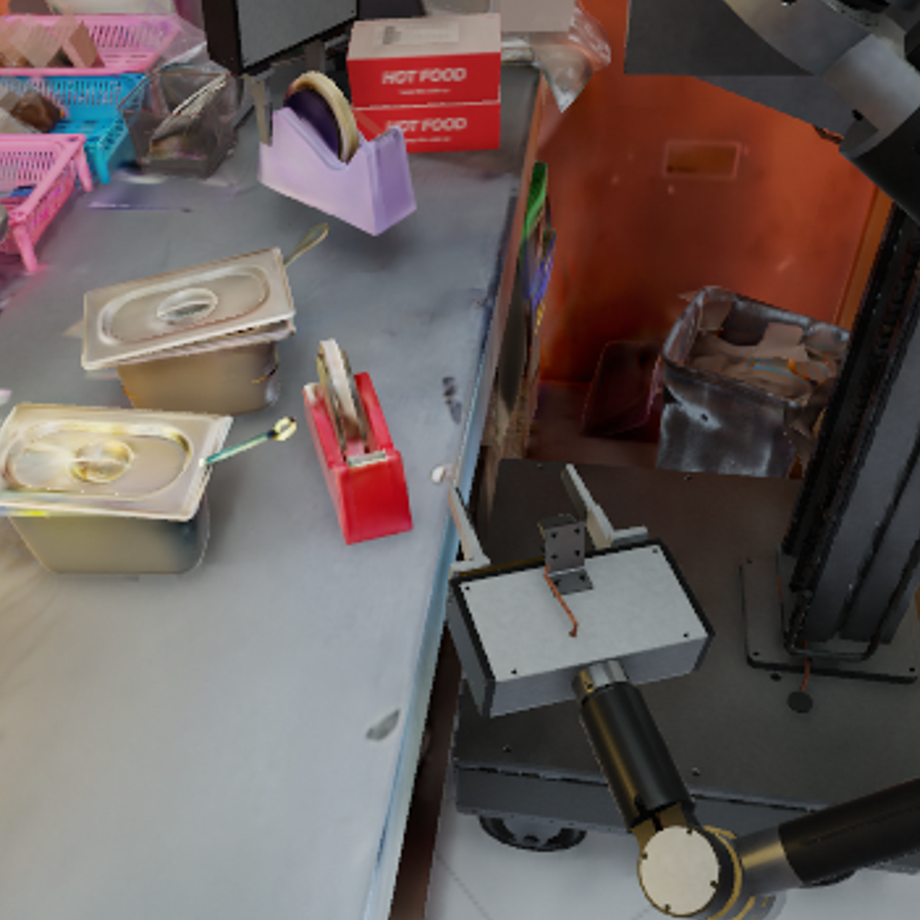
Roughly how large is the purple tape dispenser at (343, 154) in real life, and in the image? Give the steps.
Real size: about 15.4 cm
Edges: (272, 119), (413, 189)
Apparent size = sqrt((413 - 272)^2 + (189 - 119)^2) = 157 px
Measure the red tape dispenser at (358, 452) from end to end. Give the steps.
Real size: about 16.7 cm
Edges: (322, 340), (385, 536)
Apparent size = sqrt((385 - 322)^2 + (536 - 340)^2) = 206 px
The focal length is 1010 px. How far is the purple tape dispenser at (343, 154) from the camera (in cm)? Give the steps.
Distance = focal length * real size / apparent size = 1010 * 15.4 / 157 = 99.1 cm
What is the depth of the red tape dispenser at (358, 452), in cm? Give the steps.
Distance = focal length * real size / apparent size = 1010 * 16.7 / 206 = 81.9 cm
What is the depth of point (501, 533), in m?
1.387
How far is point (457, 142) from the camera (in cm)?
123.6
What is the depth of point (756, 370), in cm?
173.6
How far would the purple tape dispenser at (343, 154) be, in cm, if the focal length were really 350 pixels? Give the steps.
Distance = focal length * real size / apparent size = 350 * 15.4 / 157 = 34.3 cm
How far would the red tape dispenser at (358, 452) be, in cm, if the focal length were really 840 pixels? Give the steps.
Distance = focal length * real size / apparent size = 840 * 16.7 / 206 = 68.1 cm
